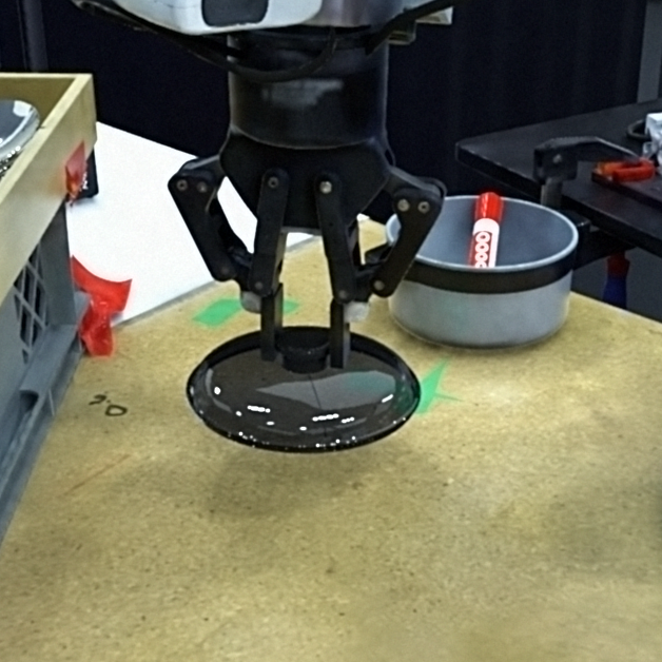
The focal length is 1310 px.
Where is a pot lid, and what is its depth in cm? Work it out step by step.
Location: (320, 420)
Endpoints: (185, 389), (420, 389)
Size in the image = 420 - 185 = 235 px
Physical size ≈ 12.2 cm
Distance from the camera = focal length * physical size / size in the image = 1310 * 12.2 / 235 = 68.0 cm
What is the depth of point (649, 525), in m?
0.661
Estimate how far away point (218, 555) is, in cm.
63.4
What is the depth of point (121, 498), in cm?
67.7
